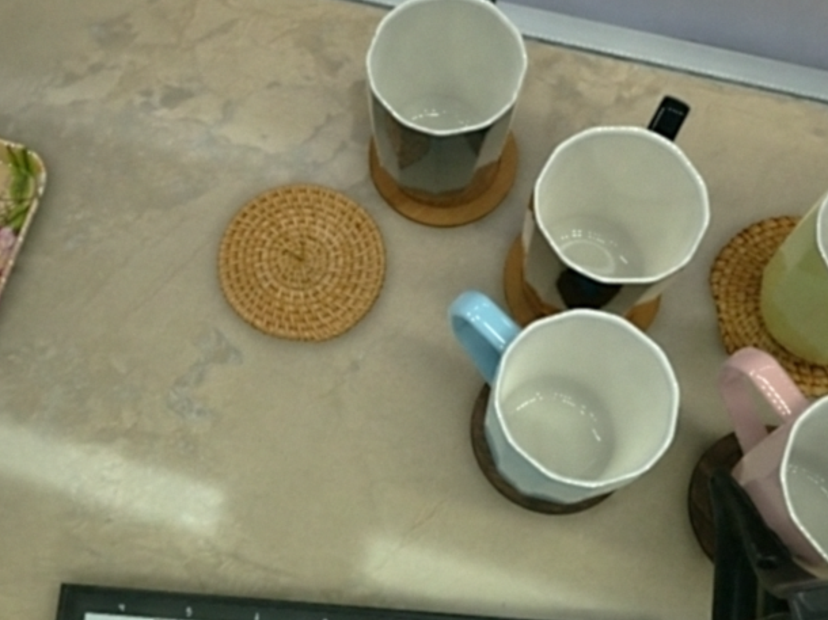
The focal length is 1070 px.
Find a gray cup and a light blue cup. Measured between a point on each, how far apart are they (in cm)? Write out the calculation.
Gray cup: at (471, 82), depth ≈ 62.6 cm
Light blue cup: at (576, 376), depth ≈ 57.9 cm
Gap across the image ≈ 17.4 cm
Depth gap = 62.6 − 57.9 = 4.7 cm
Distance = √(gap across the image² + depth gap²) = √(17.4² + 4.7²) = 18.0 cm
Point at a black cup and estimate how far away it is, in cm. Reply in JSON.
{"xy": [595, 228], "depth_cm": 62.3}
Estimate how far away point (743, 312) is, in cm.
61.4
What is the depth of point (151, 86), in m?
0.688
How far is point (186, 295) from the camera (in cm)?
63.9
